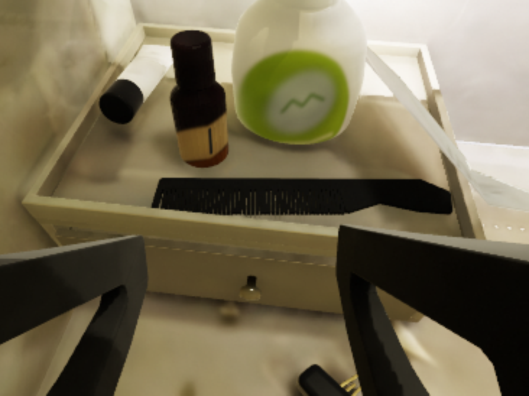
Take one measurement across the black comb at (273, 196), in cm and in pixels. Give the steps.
True span ~ 17.9 cm
Endpoints: (153, 196), (450, 196)
Span in the image = 450 - 153 = 297 px
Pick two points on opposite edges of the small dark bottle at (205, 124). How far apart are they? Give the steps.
True span ~ 3.1 cm
Endpoints: (175, 128), (226, 122)
Span in the image = sqrt((226 - 175)**2 + (128 - 122)**2) = 51 px
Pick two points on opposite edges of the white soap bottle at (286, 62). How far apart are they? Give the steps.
True span ~ 7.9 cm
Endpoints: (231, 62), (365, 62)
Span in the image = 365 - 231 = 134 px
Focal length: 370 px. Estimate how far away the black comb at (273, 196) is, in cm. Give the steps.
Depth = focal length * true span / span in the image = 370 * 17.9 / 297 = 22.3 cm
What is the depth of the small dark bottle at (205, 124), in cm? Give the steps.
Depth = focal length * true span / span in the image = 370 * 3.1 / 51 = 22.5 cm
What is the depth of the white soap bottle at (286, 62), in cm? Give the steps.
Depth = focal length * true span / span in the image = 370 * 7.9 / 134 = 21.8 cm
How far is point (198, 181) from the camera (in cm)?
22.6
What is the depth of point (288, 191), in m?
0.223
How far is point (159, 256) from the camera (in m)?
0.232
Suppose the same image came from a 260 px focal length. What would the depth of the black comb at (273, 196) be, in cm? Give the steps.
Depth = focal length * true span / span in the image = 260 * 17.9 / 297 = 15.7 cm
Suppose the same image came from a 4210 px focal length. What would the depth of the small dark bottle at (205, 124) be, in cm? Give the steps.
Depth = focal length * true span / span in the image = 4210 * 3.1 / 51 = 255.9 cm
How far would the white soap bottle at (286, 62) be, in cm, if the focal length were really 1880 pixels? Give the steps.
Depth = focal length * true span / span in the image = 1880 * 7.9 / 134 = 110.8 cm
